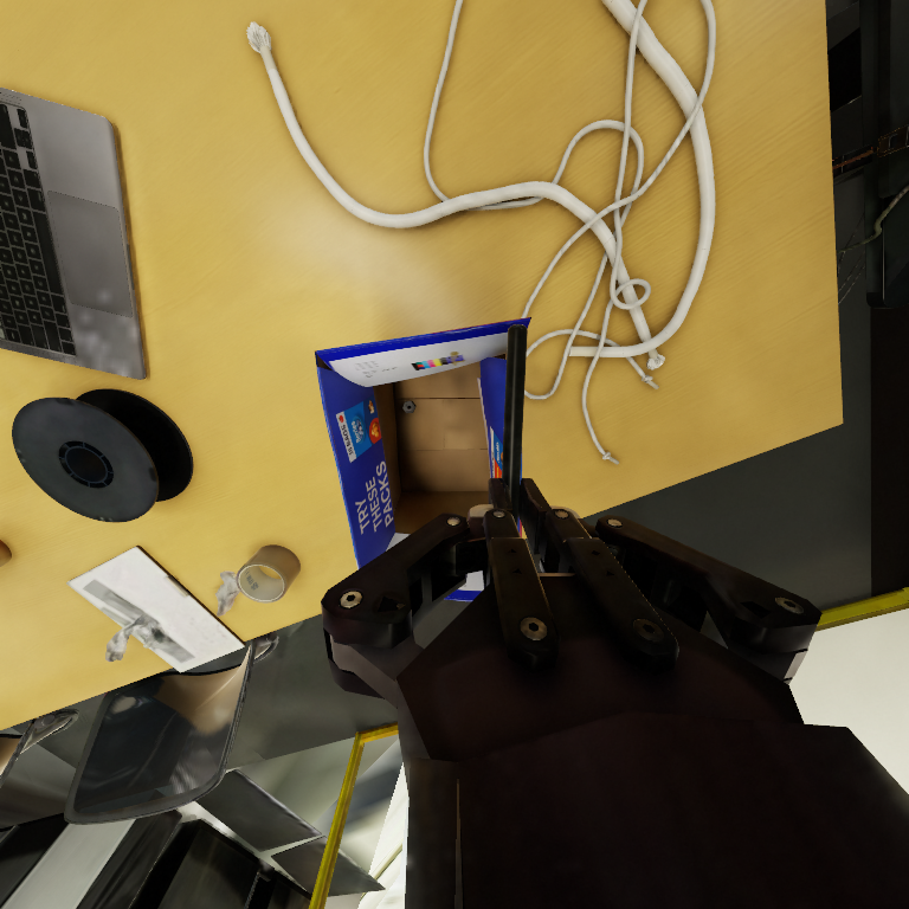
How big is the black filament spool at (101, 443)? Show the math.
True size ~ 20.8 cm
Endpoints: (93, 390), (114, 523)
Size in pixels = sqrt((114 - 93)**2 + (523 - 390)**2) = 135 px
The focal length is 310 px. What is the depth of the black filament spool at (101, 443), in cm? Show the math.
Depth = focal length * true size / size in pixels = 310 * 20.8 / 135 = 47.8 cm
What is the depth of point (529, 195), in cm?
36.7
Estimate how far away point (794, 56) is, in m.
0.327
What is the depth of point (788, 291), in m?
0.406
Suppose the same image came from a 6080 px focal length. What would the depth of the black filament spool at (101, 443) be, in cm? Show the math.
Depth = focal length * true size / size in pixels = 6080 * 20.8 / 135 = 936.8 cm
